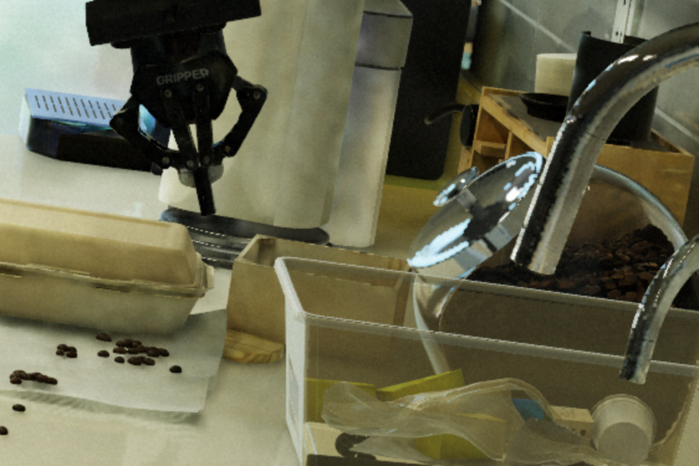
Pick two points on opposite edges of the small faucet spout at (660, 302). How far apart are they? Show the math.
Actual span: about 9.8 cm
Edges: (624, 380), (692, 237)
Apparent span = sqrt((692 - 624)^2 + (380 - 237)^2) = 158 px
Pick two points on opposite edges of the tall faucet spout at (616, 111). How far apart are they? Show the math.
Actual span: about 16.2 cm
Edges: (513, 260), (676, 27)
Apparent span = sqrt((676 - 513)^2 + (260 - 27)^2) = 284 px
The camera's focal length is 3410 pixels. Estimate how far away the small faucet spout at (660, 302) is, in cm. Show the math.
Depth = focal length * actual span / apparent span = 3410 * 9.8 / 158 = 211.5 cm
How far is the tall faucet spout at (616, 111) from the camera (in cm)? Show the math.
Depth = focal length * actual span / apparent span = 3410 * 16.2 / 284 = 194.5 cm
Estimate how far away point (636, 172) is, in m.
2.613
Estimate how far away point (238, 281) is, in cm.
265.9
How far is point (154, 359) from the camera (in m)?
2.552
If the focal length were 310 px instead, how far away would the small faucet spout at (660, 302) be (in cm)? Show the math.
Depth = focal length * actual span / apparent span = 310 * 9.8 / 158 = 19.2 cm
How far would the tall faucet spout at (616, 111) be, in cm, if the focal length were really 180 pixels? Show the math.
Depth = focal length * actual span / apparent span = 180 * 16.2 / 284 = 10.3 cm
